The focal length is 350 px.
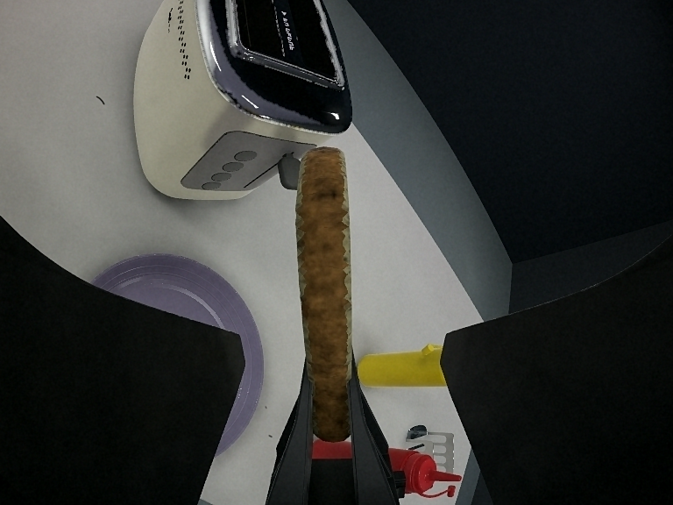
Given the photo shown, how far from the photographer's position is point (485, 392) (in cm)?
6.6

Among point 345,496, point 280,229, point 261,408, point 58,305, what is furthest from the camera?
point 280,229

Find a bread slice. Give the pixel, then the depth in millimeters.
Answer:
[317, 165], 144 millimeters

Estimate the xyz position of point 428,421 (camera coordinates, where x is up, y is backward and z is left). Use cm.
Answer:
(-30.0, -55.7, -16.3)

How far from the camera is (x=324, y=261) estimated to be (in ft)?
0.426

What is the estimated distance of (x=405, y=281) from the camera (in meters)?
0.600

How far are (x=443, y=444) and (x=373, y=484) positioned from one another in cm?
47.9

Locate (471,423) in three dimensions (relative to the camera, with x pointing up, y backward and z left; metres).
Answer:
(-0.040, -0.071, -0.032)

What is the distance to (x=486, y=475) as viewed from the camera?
2.37 inches

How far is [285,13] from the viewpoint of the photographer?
251mm

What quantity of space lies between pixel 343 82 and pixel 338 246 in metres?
0.211

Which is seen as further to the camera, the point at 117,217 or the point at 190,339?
the point at 117,217

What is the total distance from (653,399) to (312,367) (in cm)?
14.0

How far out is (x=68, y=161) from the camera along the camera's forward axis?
0.257 meters

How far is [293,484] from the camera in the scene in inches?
5.05

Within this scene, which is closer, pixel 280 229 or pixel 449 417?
pixel 280 229

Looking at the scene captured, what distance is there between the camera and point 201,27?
0.640ft

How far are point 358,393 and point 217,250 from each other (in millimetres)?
257
